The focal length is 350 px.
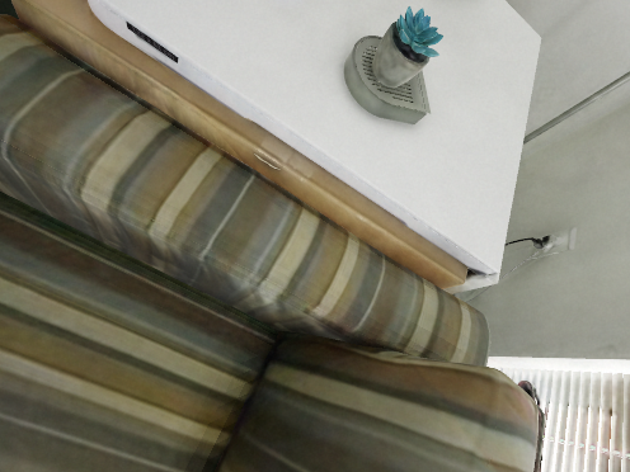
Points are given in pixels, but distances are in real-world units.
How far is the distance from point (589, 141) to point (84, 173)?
1.225 m

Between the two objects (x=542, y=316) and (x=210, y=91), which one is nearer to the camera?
(x=210, y=91)

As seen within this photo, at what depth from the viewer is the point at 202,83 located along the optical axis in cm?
40.8

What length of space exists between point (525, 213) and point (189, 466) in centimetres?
108.8

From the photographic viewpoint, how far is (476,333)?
485 mm

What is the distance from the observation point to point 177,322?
0.520 meters

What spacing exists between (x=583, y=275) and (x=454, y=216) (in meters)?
0.544

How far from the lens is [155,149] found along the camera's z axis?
1.292ft

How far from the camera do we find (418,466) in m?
0.314

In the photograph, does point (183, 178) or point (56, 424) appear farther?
point (56, 424)

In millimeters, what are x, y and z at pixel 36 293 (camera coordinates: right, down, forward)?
(-351, 75, 474)

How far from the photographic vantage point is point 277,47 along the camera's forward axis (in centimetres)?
43.5

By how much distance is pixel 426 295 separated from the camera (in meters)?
0.472

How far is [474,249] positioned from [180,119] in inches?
16.40

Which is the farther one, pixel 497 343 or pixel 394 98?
pixel 497 343

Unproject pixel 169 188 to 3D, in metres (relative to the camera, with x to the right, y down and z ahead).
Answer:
(-0.152, -0.050, 0.387)

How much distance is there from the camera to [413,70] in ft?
1.356

